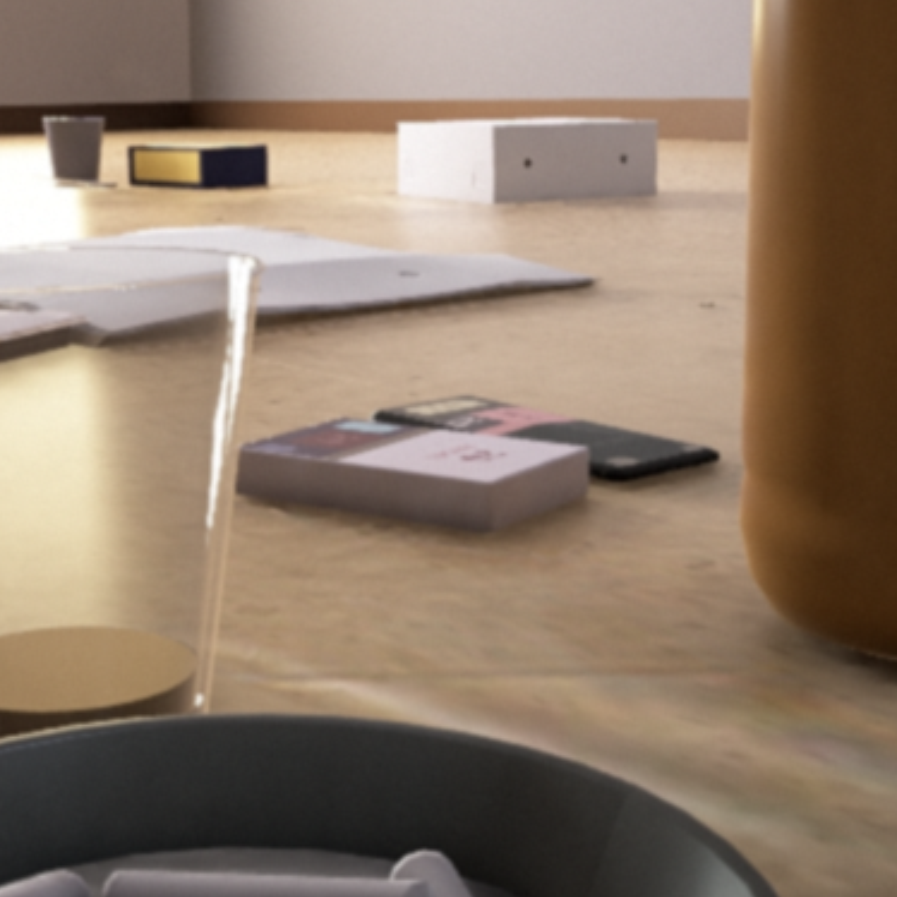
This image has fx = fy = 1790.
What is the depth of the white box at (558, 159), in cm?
192.9
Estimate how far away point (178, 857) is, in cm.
23.1
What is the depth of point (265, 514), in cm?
52.4
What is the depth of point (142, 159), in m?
2.240
